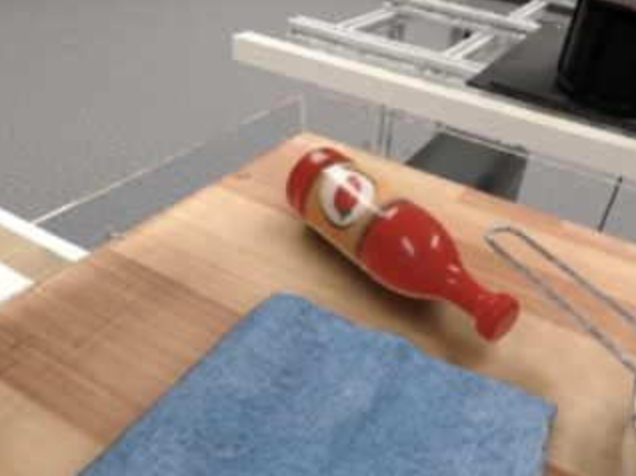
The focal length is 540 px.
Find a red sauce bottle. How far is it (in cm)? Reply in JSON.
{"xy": [383, 213], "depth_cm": 20.0}
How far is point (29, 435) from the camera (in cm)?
14.8
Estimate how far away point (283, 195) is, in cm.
26.1
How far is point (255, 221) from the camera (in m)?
0.24
